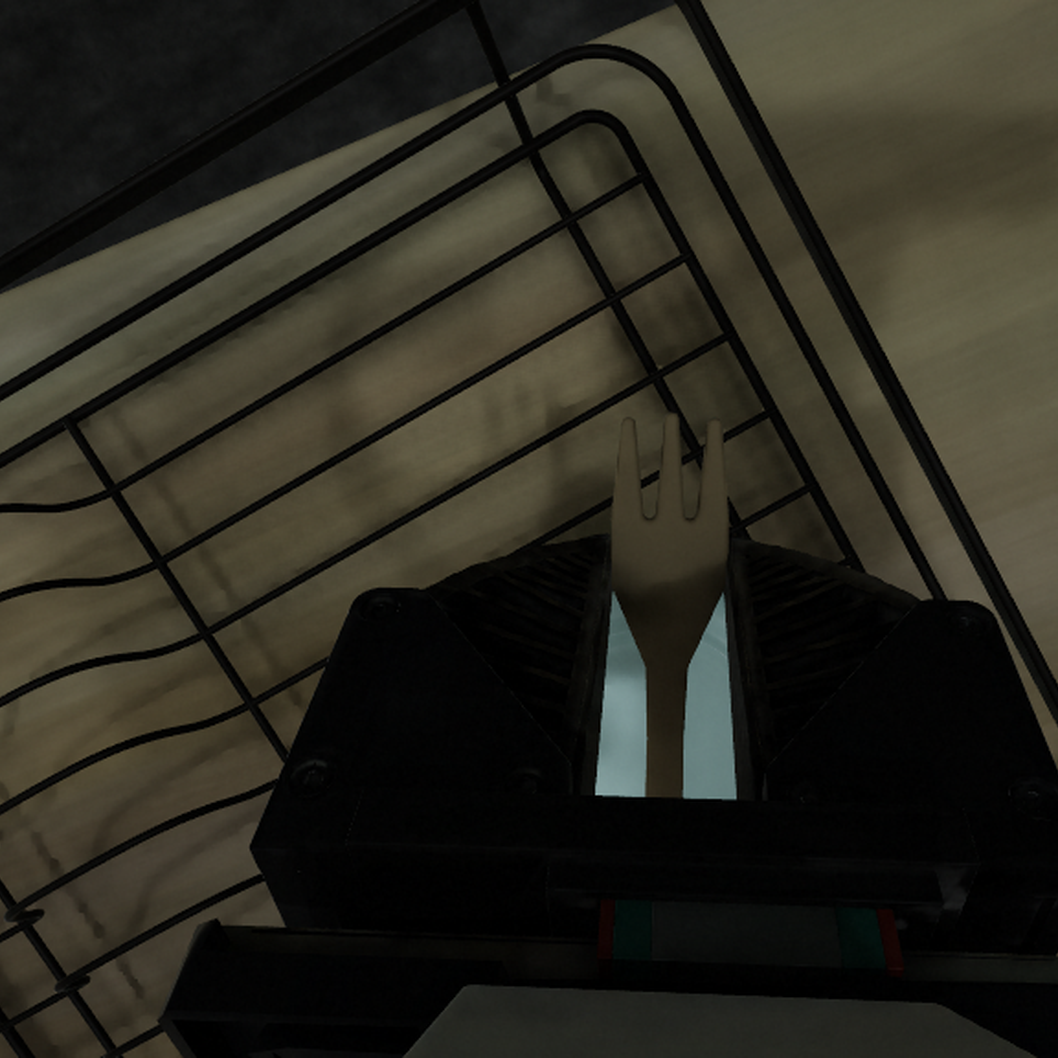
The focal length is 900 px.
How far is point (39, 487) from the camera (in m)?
0.30
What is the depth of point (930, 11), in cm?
28.5
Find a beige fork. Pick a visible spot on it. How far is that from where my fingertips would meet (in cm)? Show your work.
Where the fingertips would meet: pixel (669, 530), depth ≈ 20.1 cm
Beige fork: pixel (686, 564), depth ≈ 19.7 cm
Forward = object depth − fingertip depth = 19.7 − 20.1 = -0.4 cm
Right of the fingertips ≈ 0.3 cm
Down from the fingertips ≈ 0.7 cm
Total distance = √(forward² + right² + down²) = √((-0.4)² + 0.3² + 0.7²) = 0.9 cm
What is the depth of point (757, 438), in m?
0.30
